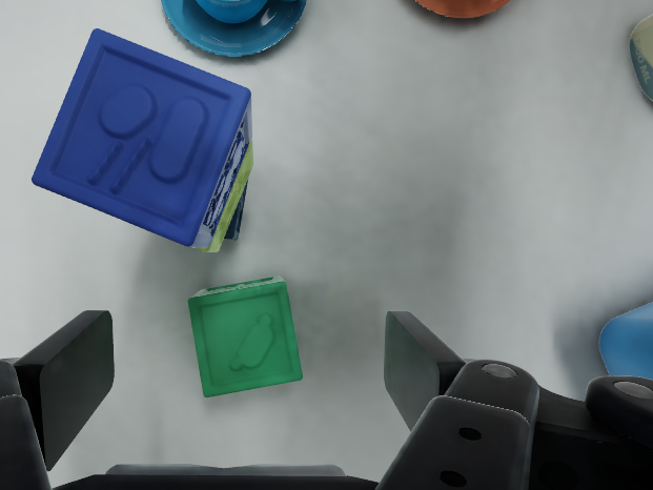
(1) Could you work out the distance between the green block at [236, 329] and the blue block at [144, 120] (m)?
Solution: 0.135 m.
(2) How far into the scene is the blue block at [144, 120], counting from the camera (m)?
Solution: 0.137 m.
(3) need width of the blue block at [144, 120]
Report lengths in m.
Solution: 0.063 m.
